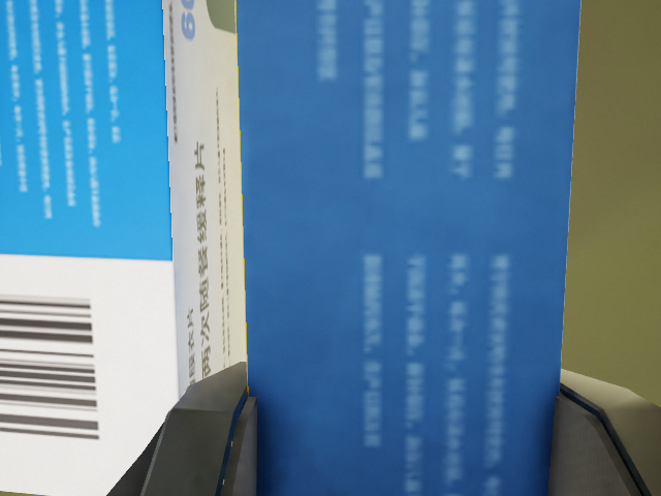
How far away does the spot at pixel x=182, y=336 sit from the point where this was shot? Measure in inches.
From the viewpoint of this photo, the spot at pixel x=182, y=336 is 6.1 in away.
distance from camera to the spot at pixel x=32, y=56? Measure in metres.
The spot at pixel x=32, y=56 has a depth from the camera of 0.145 m.
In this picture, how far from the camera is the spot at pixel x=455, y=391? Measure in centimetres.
The camera is separated from the spot at pixel x=455, y=391 by 9.2 cm.
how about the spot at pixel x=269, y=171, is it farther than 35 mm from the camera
Yes.
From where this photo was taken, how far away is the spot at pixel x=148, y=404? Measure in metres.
The spot at pixel x=148, y=404 appears at a camera distance of 0.156 m.
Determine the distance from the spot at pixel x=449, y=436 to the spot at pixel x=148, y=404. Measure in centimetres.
The estimated distance from the spot at pixel x=148, y=404 to the spot at pixel x=449, y=436 is 8.2 cm.
